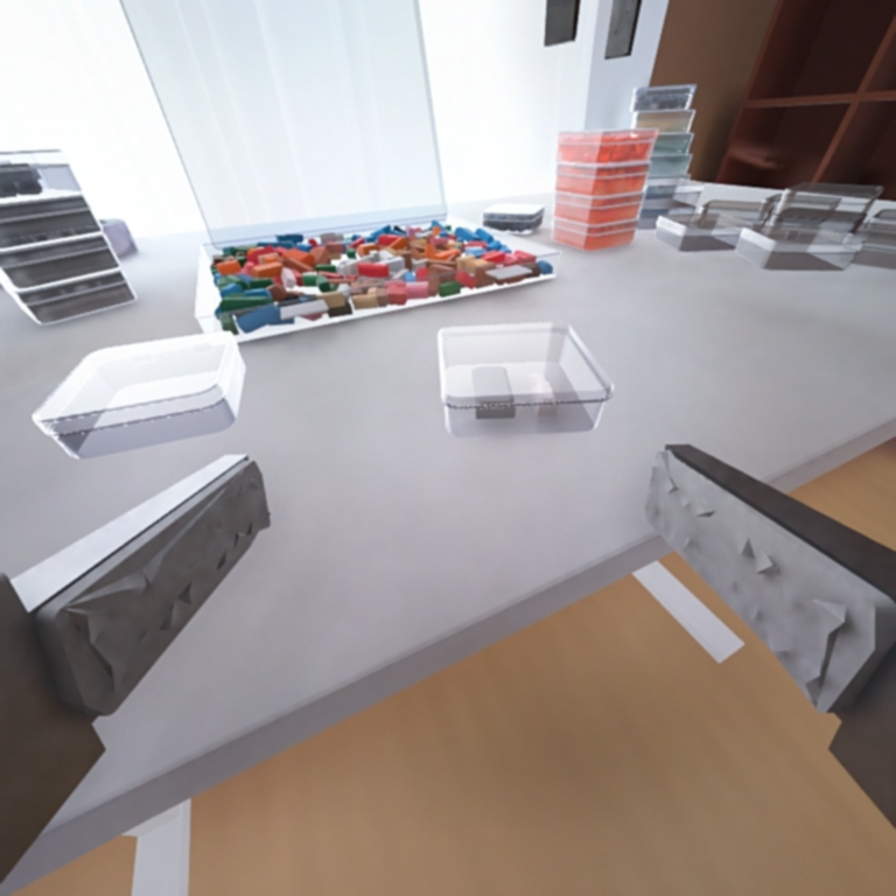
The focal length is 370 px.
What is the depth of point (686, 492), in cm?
6.0
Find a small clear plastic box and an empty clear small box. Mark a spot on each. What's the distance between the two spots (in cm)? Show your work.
Small clear plastic box: pixel (553, 398), depth: about 11.7 cm
Empty clear small box: pixel (174, 373), depth: about 13.5 cm
Difference in the image plane: about 13.4 cm
Depth difference = 13.5 - 11.7 = 1.8 cm
Distance = sqrt(difference in the image plane^2 + depth difference^2) = sqrt(13.4^2 + 1.8^2) = 13.5 cm
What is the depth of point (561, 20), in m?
0.189
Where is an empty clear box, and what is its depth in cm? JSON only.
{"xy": [719, 233], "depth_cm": 29.1}
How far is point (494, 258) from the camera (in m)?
0.257
